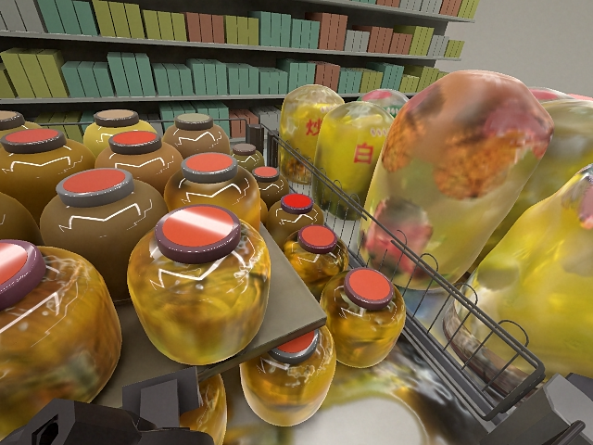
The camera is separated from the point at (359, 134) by 0.667 meters.
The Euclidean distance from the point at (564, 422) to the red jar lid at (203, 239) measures 0.378 meters.
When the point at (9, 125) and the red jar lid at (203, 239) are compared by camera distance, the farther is the point at (9, 125).
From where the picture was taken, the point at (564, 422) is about 0.268 meters away.
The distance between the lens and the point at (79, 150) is 0.409 meters.
